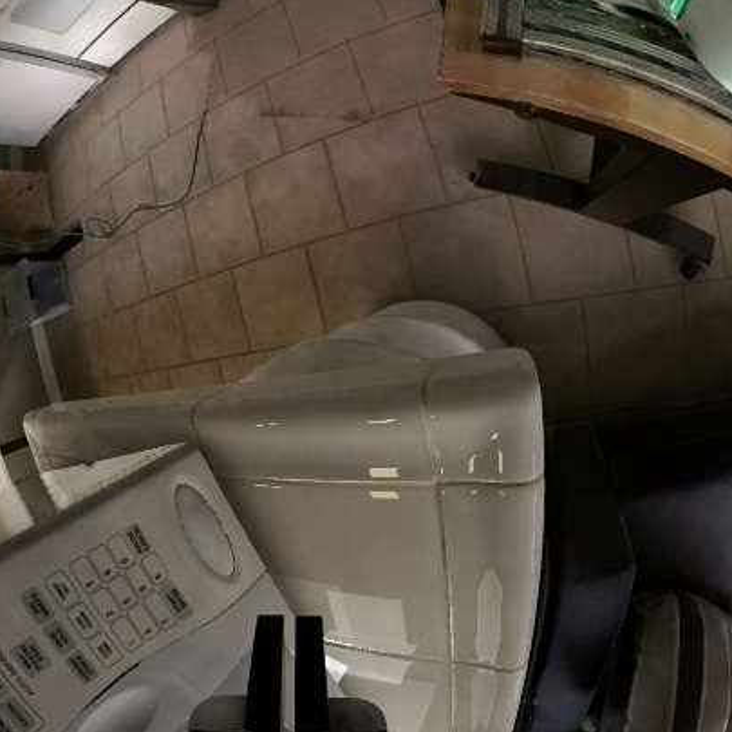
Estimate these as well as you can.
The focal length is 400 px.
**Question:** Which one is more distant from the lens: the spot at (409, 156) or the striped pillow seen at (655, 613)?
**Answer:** The spot at (409, 156)

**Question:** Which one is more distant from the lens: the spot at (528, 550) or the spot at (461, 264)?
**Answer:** The spot at (461, 264)

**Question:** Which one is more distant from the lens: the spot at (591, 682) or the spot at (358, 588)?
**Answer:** The spot at (591, 682)

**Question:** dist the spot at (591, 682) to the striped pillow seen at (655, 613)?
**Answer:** About 180 millimeters

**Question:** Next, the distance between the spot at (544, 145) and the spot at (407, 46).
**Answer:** About 486 millimeters

